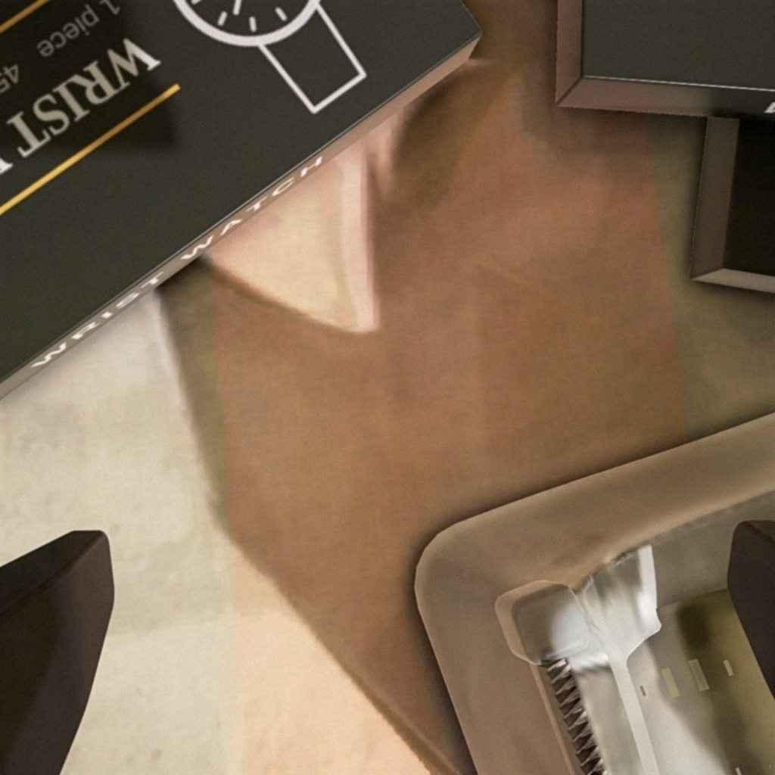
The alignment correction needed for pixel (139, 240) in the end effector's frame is 2.5 inches to the left and 0.9 inches up.
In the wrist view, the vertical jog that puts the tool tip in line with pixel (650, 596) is 1.6 inches down.
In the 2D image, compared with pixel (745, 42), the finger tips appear lower.
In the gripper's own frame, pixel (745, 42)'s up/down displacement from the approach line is 2.7 inches up.
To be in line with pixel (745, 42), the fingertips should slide 3.4 inches to the right.
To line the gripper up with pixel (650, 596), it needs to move 2.0 inches to the right.
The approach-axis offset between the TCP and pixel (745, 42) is 5.0 inches.
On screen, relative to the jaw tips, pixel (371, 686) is lower.
